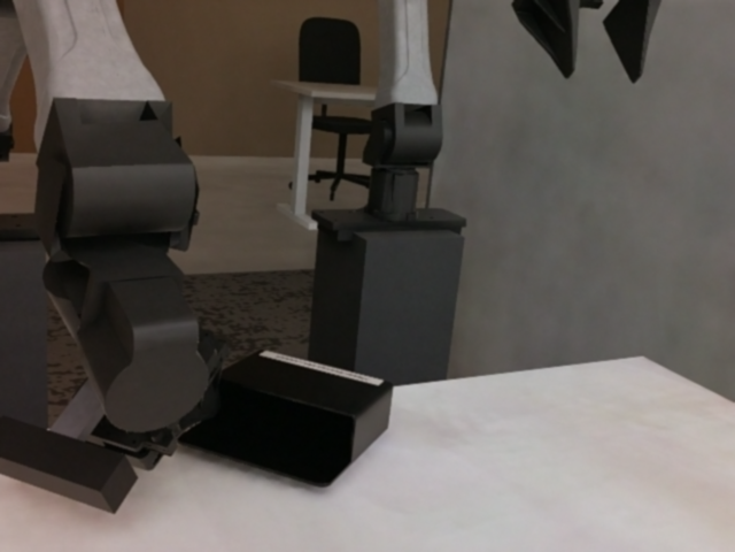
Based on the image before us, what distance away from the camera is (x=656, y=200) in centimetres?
142.6

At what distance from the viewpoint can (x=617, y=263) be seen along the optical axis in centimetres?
151.5

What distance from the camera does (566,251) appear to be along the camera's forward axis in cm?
163.8

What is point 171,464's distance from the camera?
1.981 ft

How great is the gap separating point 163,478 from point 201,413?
0.06 metres

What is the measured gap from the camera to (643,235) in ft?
4.77

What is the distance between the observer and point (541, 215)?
5.589 feet

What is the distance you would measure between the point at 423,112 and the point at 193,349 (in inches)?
26.34

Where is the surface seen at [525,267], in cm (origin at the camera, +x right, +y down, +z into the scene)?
(32.8, -1.8, 175.8)

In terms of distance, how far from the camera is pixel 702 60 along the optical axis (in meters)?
1.33

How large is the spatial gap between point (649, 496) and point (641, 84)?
0.99 meters

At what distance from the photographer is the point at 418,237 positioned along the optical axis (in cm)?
104.7

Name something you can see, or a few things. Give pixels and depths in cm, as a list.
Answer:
- black holder (294,396): 62.6 cm

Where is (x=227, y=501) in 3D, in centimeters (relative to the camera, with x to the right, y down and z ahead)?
(-9.3, 15.0, 56.4)

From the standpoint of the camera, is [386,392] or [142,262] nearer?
[142,262]

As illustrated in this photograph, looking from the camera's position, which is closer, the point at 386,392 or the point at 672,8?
the point at 386,392

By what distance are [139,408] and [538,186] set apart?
4.489 feet
